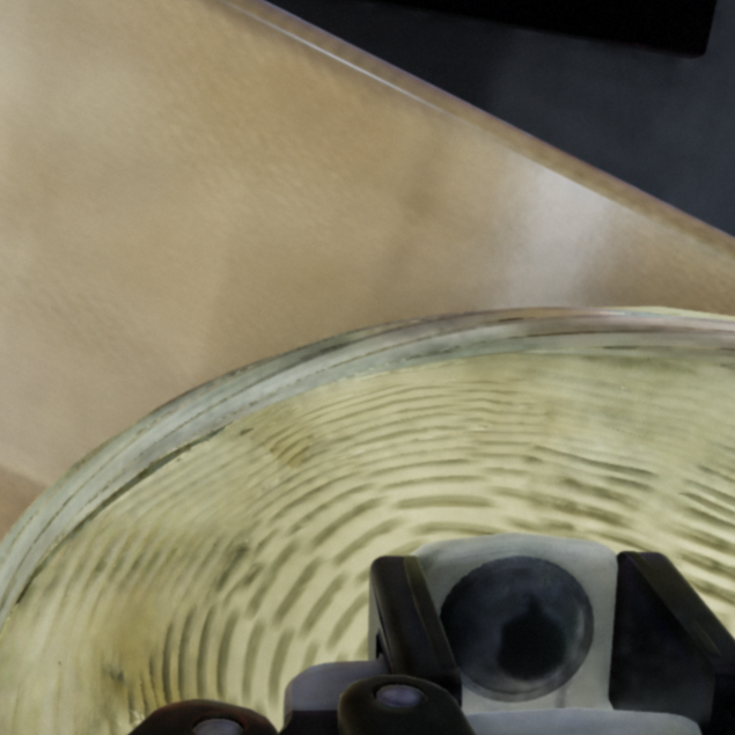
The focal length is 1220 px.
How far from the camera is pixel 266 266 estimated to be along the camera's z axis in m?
0.231

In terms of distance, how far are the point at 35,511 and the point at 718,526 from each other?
5.08 inches

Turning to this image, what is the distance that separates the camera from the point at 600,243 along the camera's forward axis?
9.24 inches

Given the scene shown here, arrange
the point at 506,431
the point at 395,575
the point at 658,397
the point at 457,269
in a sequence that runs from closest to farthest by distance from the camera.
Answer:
1. the point at 395,575
2. the point at 658,397
3. the point at 506,431
4. the point at 457,269

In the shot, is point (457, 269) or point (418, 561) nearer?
point (418, 561)

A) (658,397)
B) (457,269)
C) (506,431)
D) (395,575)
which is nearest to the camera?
(395,575)

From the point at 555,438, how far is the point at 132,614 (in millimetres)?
79

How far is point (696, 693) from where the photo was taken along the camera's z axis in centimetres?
13.9

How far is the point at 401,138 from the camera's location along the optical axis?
0.230 metres

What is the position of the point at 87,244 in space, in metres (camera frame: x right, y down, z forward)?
(-0.053, -0.023, 0.229)

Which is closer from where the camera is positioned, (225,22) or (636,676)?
(636,676)

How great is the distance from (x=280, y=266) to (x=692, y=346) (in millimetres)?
88

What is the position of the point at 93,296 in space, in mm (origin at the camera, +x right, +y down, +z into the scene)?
(-52, -13, 230)

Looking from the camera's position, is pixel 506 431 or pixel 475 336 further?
pixel 506 431

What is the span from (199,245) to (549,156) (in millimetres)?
68

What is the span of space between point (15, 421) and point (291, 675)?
0.072m

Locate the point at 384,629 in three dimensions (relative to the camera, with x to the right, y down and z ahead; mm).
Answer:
(2, 32, 147)

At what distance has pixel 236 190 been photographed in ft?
0.753

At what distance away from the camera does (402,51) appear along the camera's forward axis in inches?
45.03

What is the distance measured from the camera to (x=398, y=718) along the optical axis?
0.383 ft

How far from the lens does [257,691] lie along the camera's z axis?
0.233m

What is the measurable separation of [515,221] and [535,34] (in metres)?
0.966

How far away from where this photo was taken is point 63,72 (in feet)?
0.738
